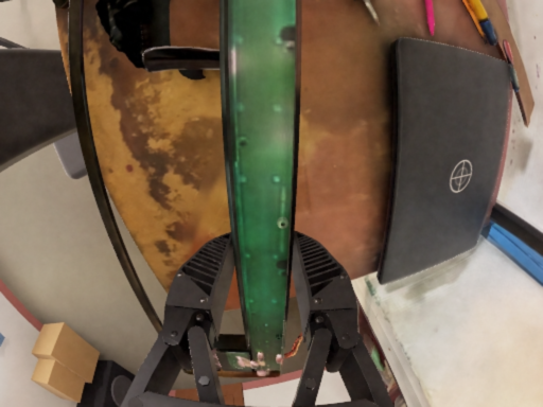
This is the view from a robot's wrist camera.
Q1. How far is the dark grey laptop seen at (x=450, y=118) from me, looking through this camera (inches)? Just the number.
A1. 8.9

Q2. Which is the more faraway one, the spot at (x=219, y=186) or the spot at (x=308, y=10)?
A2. spot at (x=219, y=186)

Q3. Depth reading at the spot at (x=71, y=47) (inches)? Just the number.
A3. 3.2

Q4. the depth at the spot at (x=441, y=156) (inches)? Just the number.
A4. 9.8

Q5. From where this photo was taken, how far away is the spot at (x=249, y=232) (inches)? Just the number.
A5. 5.7

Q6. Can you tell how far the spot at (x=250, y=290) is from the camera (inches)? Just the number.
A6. 6.8

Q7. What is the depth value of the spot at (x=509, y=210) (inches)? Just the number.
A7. 12.8

